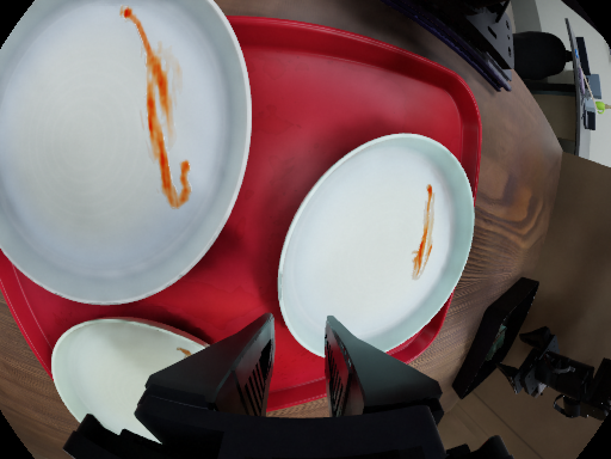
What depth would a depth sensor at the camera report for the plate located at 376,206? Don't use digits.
One hundred sixty-six millimetres.
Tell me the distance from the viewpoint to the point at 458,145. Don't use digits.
One hundred eighty-three millimetres.
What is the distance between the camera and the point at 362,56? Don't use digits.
One hundred twenty-seven millimetres.
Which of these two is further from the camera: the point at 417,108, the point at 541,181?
The point at 541,181.
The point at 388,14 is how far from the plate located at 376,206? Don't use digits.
One hundred fifty-two millimetres.
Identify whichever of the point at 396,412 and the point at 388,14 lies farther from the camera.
The point at 388,14.
